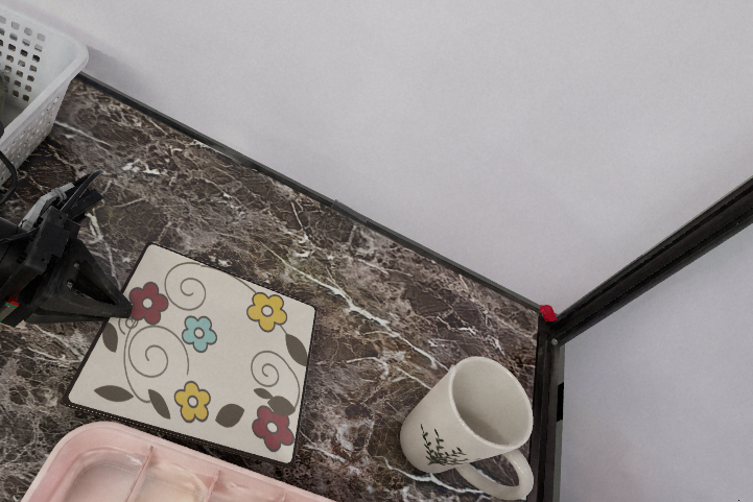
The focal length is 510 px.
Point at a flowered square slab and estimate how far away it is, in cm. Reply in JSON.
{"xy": [230, 338], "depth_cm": 53.7}
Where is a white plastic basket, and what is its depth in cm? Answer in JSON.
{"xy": [56, 47], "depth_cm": 58.1}
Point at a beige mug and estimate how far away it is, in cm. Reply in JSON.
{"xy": [455, 435], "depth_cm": 49.0}
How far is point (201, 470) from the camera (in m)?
0.445
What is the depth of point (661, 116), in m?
0.558
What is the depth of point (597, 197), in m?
0.655
